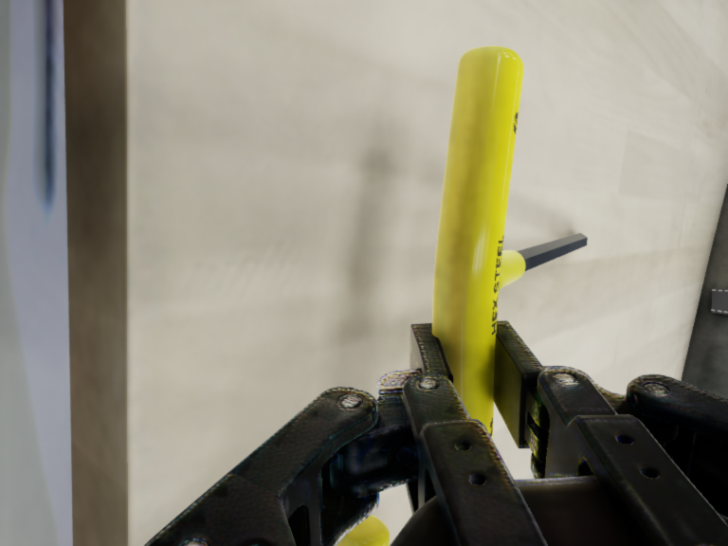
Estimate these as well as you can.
What's the distance between the yellow handled hex key at column 472, row 315 and pixel column 225, row 112? 8.3 centimetres
Is the distance from the camera to pixel column 550, row 14 smaller than the distance from the camera to pixel column 197, row 360? (Y/N) N
What is the distance between the camera and the yellow handled hex key at column 472, row 315? 14.6 centimetres
What distance separates pixel column 306, row 102 from pixel column 550, row 14? 15.7 centimetres
